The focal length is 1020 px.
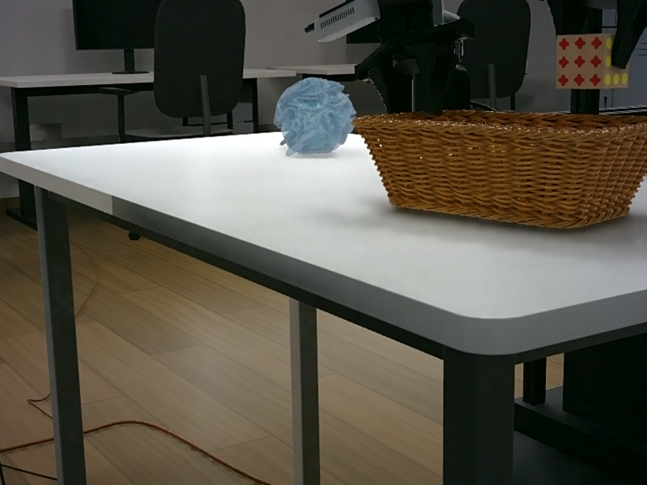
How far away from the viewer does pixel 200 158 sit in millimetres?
1528

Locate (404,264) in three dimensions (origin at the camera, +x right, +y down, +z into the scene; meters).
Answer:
(0.065, 0.018, 0.811)

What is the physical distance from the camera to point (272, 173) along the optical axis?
1349 mm

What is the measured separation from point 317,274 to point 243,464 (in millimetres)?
1519

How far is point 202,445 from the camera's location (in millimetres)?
2362

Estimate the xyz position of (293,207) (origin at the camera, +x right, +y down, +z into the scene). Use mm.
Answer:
(-32, -37, 1087)

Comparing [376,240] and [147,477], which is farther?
[147,477]

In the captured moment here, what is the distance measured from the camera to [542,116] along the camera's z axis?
109.8 centimetres

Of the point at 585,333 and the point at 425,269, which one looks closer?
the point at 585,333

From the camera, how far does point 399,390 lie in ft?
8.833

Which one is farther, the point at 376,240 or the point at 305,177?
the point at 305,177

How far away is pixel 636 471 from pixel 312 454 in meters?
0.612

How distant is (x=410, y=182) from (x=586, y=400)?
2.992ft

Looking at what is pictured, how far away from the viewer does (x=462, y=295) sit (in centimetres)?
71.2

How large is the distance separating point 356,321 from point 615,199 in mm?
285

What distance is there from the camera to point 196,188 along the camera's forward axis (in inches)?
48.67

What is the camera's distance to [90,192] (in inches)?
49.61
